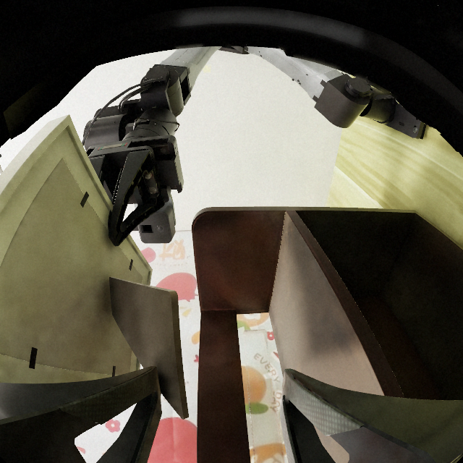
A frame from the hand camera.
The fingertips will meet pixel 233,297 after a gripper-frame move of 0.3 in right, 1.5 in down and 10.8 in forward.
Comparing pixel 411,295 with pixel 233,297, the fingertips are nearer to pixel 233,297.
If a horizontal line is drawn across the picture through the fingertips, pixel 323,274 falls above it.
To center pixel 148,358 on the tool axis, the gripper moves 1.3 in left and 0.2 in up.
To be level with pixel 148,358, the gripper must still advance 0.3 in.
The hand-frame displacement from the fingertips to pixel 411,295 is 12.7 in right, 1.7 in down and 8.4 in forward.
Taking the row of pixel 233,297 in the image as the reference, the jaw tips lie below it.
